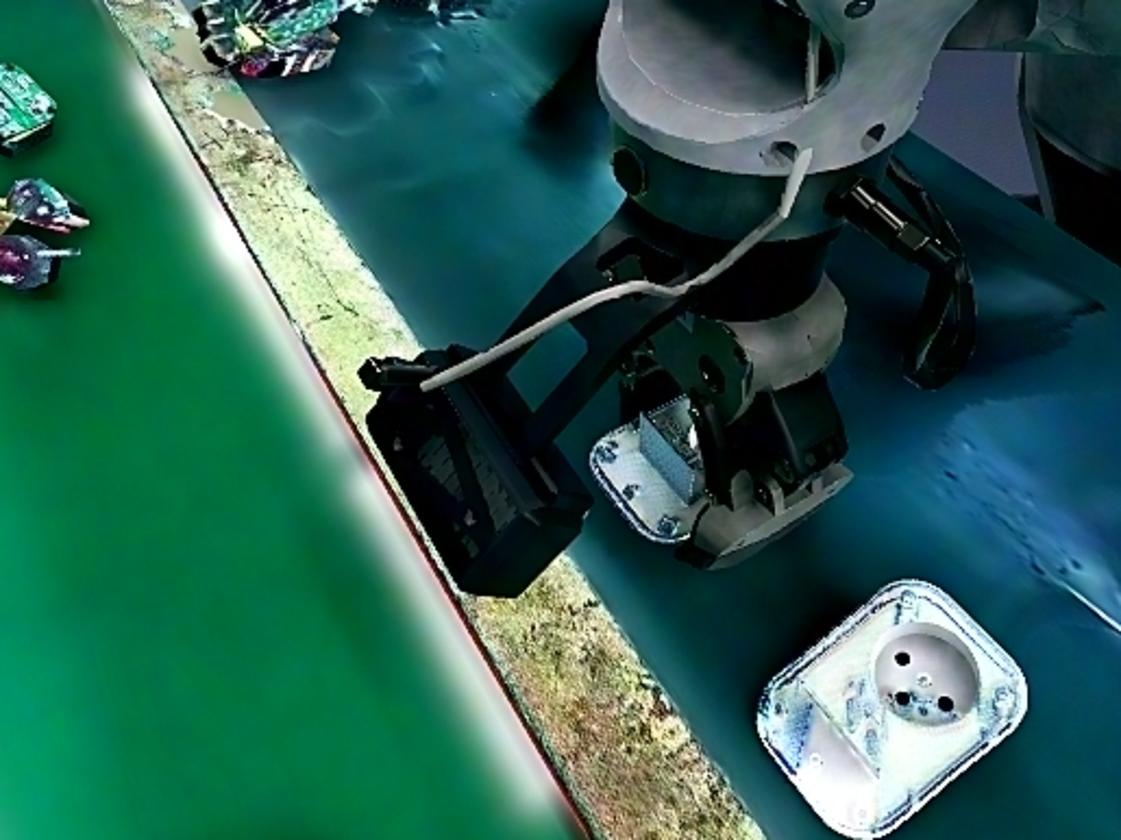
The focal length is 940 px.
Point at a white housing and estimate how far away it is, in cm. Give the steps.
Location: (863, 782)
Edge pixels: (795, 785), (982, 628)
Size in pixels = √((982 − 795)² + (785 − 628)²) = 244 px
Physical size ≈ 8.1 cm
Distance from the camera = focal length × physical size ÷ size in pixels = 940 × 8.1 ÷ 244 = 31.2 cm
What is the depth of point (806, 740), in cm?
31.7
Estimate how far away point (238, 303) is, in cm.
47.9
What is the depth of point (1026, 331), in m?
0.46
